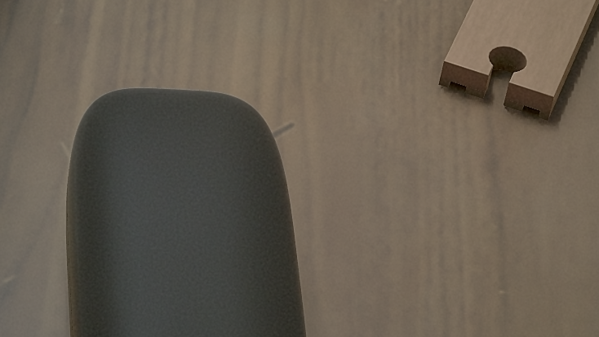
Q1. In this picture, how far from the camera is the black glasses case located at <140, 295>? Reply in plain English.
A1. From the viewpoint of this photo, the black glasses case located at <140, 295> is 94.4 centimeters away.

Q2. From this vantage point, how far off is pixel <384, 321>? Reply in plain English.
A2. The range from the camera to pixel <384, 321> is 101.2 centimeters.

Q3. please estimate depth for pixel <295, 57>
Reply in plain English.
A3. The camera is separated from pixel <295, 57> by 109.8 centimeters.

Q4. How far is pixel <523, 234> from where the picture was taken? Reply in plain English.
A4. The camera's distance to pixel <523, 234> comes out to 105.0 centimeters.

Q5. What's the z-distance of pixel <51, 28> from the camera? Reply in plain English.
A5. The distance between the lens and pixel <51, 28> is 109.1 centimeters.

Q6. Find the depth of pixel <479, 140>. Reply in plain English.
A6. Pixel <479, 140> sits 108.0 centimeters from the camera.

Q7. What depth would a depth sensor at the camera report for pixel <348, 113>? Reply in plain English.
A7. In this image, the depth of pixel <348, 113> is roughly 108.1 centimeters.

Q8. Distance between the black glasses case located at <140, 295> and pixel <479, 140> please
Reply in plain English.
A8. The actual distance between the black glasses case located at <140, 295> and pixel <479, 140> is close to 17.8 centimeters.

